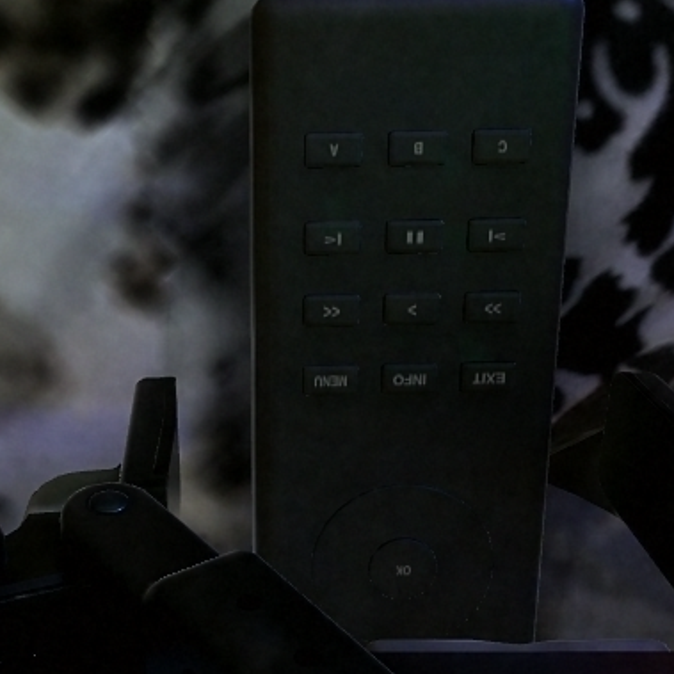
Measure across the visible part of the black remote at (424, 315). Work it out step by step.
Actual size ≈ 5.0 cm
Edge pixels: (251, 315), (560, 315)
Size in the image = 560 - 251 = 309 px
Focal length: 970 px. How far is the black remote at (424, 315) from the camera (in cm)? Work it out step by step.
Depth = focal length · actual size / size in the image = 970 · 5.0 / 309 = 15.7 cm
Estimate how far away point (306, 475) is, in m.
0.165
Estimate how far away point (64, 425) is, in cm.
18.8
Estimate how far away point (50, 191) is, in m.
0.168
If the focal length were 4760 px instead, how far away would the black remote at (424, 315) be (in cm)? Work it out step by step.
Depth = focal length · actual size / size in the image = 4760 · 5.0 / 309 = 77.0 cm
